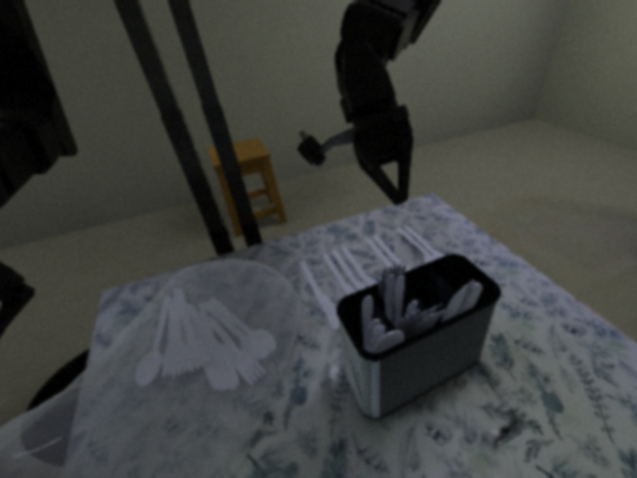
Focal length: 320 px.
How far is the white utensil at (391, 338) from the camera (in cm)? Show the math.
True size ≈ 3.1 cm
Endpoints: (373, 348), (403, 333)
Apparent size = √((403 - 373)² + (348 - 333)²) = 34 px
Depth = focal length · true size / apparent size = 320 · 3.1 / 34 = 29.2 cm
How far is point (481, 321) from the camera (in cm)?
36.0
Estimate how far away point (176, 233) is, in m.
1.988
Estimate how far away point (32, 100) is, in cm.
55.3
